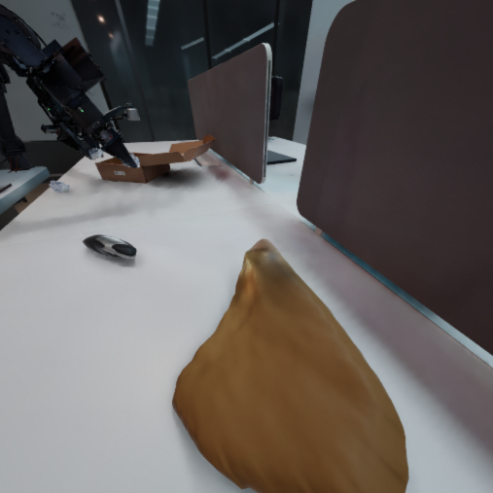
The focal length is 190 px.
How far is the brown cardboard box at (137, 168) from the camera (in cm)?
72.7
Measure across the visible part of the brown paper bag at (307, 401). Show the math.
Actual size ≈ 13.2 cm
Edge pixels: (223, 475), (362, 354)
Size in the image = √((362 − 223)² + (475 − 354)²) = 184 px
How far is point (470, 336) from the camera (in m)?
0.228
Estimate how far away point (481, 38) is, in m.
0.169
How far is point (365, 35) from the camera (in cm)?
25.1
